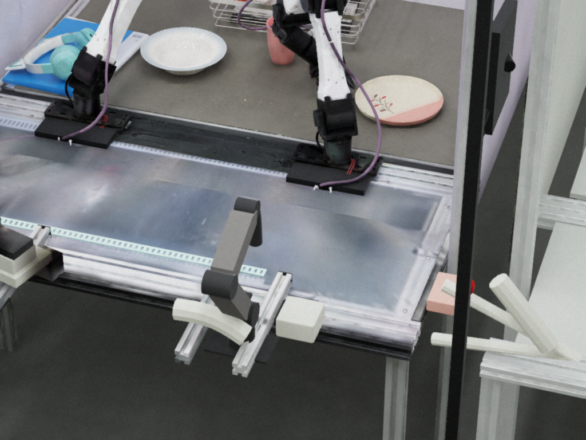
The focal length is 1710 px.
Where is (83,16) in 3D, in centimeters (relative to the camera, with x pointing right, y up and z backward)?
(-54.3, 52.5, -442.6)

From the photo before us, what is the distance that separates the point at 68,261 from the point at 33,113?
1.963 ft

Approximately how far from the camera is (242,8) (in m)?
4.037

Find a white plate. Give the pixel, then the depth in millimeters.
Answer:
(170, 52), 4261 millimeters

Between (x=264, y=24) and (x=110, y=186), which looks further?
(x=264, y=24)

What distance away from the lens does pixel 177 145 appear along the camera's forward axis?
392.9 cm

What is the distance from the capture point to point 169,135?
396.8 centimetres

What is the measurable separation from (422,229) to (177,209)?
0.535 meters

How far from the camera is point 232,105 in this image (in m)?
4.080

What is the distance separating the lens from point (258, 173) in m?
3.844

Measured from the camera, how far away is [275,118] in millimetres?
4036

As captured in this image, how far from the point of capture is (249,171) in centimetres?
384.9

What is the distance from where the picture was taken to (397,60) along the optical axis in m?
4.252

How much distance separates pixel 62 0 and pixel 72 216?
1010mm

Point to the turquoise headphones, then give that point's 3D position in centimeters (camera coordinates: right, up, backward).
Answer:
(70, 54), at (-53.3, 39.5, -409.4)

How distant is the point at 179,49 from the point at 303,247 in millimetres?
867

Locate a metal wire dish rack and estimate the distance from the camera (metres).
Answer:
(349, 16), 4.203 metres

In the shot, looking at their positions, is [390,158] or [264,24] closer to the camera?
[390,158]

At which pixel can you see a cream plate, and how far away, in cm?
(416, 92), 410.7 cm

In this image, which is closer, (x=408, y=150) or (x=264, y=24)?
(x=408, y=150)

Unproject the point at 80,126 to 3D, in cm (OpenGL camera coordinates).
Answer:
(-49.3, 21.6, -397.1)
